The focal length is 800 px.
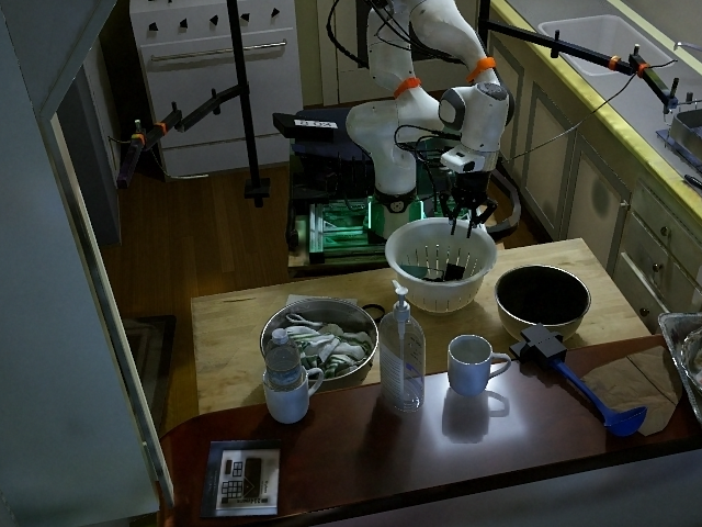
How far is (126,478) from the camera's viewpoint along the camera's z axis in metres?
1.305

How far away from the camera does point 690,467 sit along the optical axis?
1627mm

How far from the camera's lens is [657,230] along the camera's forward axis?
2542 millimetres

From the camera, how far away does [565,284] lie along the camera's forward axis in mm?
1892

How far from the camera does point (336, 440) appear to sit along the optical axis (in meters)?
1.476

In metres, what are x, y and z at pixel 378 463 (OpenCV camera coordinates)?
(0.050, 0.357, 1.432)

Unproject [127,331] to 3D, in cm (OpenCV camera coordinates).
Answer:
(-92.2, 27.9, 330.5)

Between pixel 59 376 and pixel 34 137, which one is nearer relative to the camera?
pixel 34 137

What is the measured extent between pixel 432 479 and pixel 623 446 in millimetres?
352

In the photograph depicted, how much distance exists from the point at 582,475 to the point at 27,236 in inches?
44.20

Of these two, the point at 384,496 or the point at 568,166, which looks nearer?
the point at 384,496

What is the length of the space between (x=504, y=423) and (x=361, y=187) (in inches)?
43.66

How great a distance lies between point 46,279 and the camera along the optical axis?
1.037m

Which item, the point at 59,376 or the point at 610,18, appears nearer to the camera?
the point at 59,376

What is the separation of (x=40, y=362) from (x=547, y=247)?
4.684 ft

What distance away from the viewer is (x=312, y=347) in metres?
1.720

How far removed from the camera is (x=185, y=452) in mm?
1466
